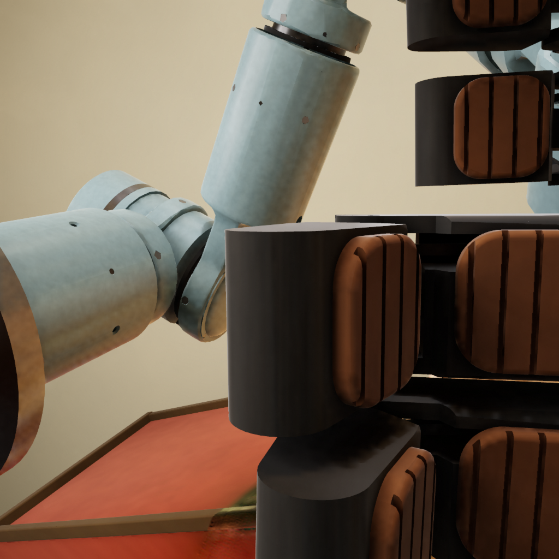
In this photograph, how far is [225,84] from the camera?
4.338ft

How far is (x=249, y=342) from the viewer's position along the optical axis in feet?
0.172

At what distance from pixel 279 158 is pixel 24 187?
1.521m

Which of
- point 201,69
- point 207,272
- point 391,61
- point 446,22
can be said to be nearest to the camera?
point 446,22

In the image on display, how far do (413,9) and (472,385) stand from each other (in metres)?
0.065

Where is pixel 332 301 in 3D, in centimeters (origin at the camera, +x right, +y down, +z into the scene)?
(0.5, 0.2, 5.4)

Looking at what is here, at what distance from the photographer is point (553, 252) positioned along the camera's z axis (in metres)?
0.065

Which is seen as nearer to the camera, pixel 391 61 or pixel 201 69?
pixel 391 61

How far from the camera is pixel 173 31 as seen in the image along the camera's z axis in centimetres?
134.8

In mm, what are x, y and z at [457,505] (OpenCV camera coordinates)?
(23, 29, 71)

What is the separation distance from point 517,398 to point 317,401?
0.036 metres

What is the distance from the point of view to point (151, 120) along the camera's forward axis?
1433mm

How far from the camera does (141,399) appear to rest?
167.9 cm

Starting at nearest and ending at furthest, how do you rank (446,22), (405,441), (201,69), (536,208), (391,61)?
(405,441), (446,22), (536,208), (391,61), (201,69)

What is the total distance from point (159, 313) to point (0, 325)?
176 mm

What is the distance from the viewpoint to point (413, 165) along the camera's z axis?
1184 mm

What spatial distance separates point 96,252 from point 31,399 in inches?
4.45

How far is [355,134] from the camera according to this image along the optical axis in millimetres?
1220

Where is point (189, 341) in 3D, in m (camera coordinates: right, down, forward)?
(-0.251, 0.172, 1.549)

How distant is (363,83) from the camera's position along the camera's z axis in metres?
1.187

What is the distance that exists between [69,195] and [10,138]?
0.865 feet

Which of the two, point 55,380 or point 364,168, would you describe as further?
point 55,380

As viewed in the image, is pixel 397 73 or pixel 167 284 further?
pixel 397 73
